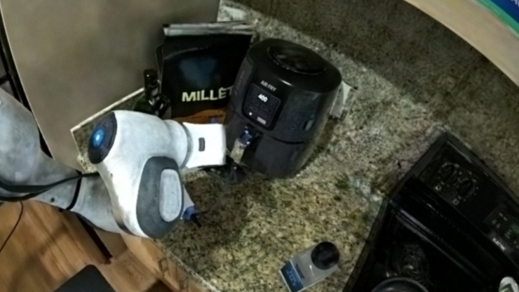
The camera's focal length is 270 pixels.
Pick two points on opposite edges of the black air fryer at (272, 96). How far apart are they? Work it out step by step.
True size ≈ 25.8 cm
Endpoints: (235, 78), (326, 123)
Size in the image = √((326 − 235)² + (123 − 78)²) = 102 px
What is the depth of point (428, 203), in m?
0.675
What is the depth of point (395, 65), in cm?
60.0
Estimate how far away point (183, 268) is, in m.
0.587
